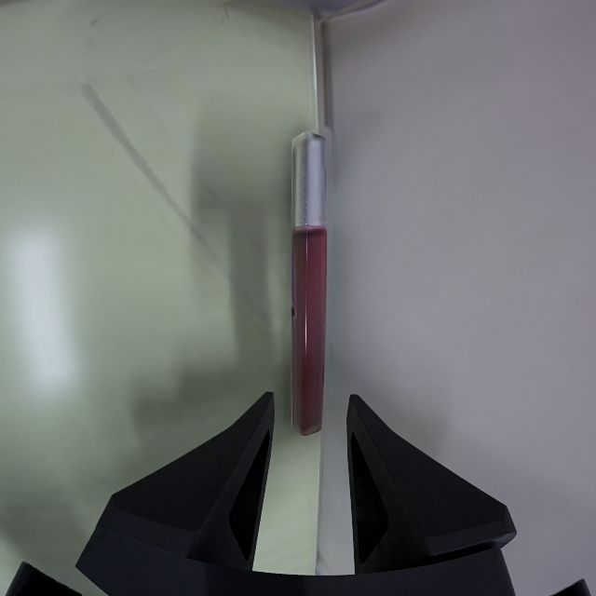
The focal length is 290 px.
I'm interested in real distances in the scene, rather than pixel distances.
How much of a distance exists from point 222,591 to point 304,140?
136mm

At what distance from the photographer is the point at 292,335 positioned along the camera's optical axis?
125mm

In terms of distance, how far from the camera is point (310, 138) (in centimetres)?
10.8

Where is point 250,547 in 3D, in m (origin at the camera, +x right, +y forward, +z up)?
(-0.015, 0.067, -0.078)

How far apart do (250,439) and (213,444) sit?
0.010m

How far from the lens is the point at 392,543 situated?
4.3 cm

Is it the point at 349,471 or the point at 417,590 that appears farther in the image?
the point at 349,471

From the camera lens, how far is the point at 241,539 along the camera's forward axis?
0.225 ft

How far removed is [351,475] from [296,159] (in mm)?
125

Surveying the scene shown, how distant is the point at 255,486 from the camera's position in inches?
3.25

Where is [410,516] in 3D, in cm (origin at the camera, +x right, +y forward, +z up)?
(2.0, 3.8, -3.8)

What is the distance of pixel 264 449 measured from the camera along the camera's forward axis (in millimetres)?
93

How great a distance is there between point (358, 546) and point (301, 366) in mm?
75

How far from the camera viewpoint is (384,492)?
0.175ft

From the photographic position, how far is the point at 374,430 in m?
0.073

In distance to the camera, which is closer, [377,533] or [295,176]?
[377,533]

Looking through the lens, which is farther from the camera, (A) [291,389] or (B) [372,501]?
(A) [291,389]

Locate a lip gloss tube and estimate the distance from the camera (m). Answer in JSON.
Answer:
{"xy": [308, 257], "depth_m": 0.114}
